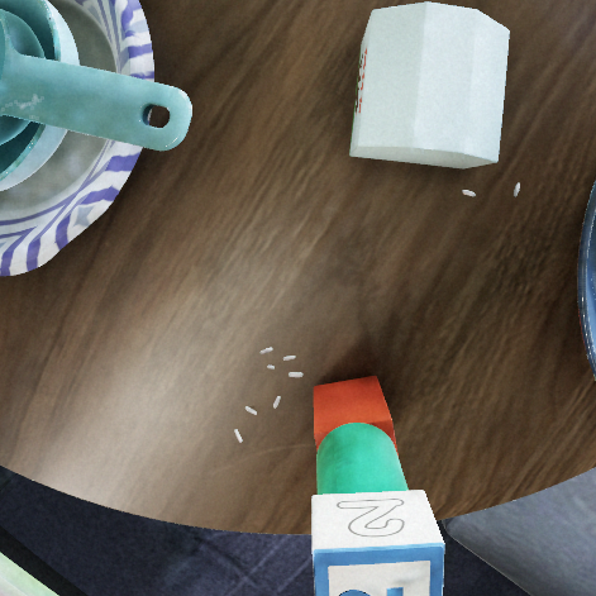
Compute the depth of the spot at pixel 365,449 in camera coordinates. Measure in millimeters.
Maybe 207 mm.
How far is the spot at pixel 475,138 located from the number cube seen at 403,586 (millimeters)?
143 mm or so.
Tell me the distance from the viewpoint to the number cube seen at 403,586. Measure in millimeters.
Somewhere near 144 mm.
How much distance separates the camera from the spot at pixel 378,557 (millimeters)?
Close to 142 mm.
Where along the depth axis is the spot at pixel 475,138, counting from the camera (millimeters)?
211 mm or so.
